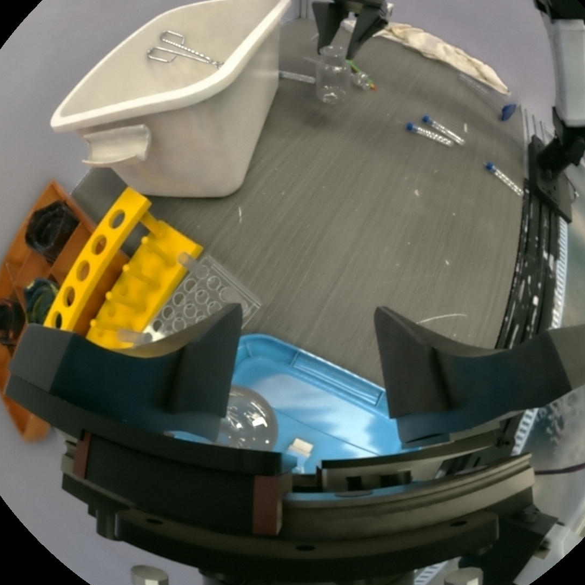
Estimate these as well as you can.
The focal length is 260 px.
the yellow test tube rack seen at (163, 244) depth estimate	30 centimeters
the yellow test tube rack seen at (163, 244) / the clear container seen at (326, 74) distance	29 centimeters
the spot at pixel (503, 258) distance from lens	29 centimeters
